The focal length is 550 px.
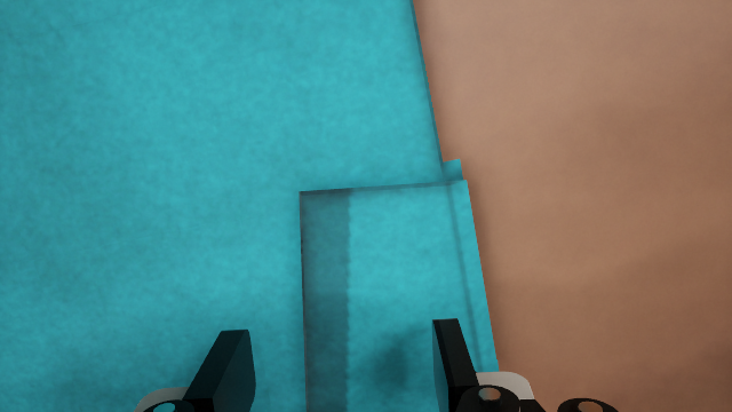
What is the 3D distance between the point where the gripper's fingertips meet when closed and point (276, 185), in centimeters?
5.8

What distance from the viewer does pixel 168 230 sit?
0.191 meters

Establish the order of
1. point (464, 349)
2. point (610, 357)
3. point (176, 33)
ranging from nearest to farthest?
point (464, 349)
point (176, 33)
point (610, 357)

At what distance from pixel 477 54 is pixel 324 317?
4.03 inches

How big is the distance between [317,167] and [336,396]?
0.267 ft

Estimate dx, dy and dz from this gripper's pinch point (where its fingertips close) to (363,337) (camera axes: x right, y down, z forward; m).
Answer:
(0.006, 0.004, 0.026)

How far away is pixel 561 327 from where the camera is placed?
19.8 centimetres

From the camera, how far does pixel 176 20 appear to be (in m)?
0.176

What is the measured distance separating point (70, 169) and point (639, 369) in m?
0.213

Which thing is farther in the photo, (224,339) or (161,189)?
(161,189)

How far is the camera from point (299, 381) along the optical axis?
20.0 cm

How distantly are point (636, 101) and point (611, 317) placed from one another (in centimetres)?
7.6

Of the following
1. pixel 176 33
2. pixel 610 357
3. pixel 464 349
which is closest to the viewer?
pixel 464 349

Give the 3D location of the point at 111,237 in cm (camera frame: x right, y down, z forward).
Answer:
(-8.9, 1.1, 19.3)

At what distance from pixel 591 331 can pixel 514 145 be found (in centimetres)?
7.3

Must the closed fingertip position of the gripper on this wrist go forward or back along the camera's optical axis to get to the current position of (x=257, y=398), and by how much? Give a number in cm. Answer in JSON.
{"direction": "forward", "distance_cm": 3.9}

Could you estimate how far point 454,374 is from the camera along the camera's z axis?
0.412ft

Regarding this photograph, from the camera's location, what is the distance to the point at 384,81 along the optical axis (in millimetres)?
178

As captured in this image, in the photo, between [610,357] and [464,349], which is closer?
[464,349]

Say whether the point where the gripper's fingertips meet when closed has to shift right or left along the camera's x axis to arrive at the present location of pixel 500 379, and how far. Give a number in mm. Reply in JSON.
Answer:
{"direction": "right", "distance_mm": 38}

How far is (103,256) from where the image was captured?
194 mm

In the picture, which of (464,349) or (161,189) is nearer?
(464,349)

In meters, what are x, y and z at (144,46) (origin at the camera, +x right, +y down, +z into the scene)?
(-0.072, -0.052, 0.178)

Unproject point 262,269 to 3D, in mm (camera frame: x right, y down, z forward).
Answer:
(-36, 22, 193)

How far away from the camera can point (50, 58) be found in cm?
18.1

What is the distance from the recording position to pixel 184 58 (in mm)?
179

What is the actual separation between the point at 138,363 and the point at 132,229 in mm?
51
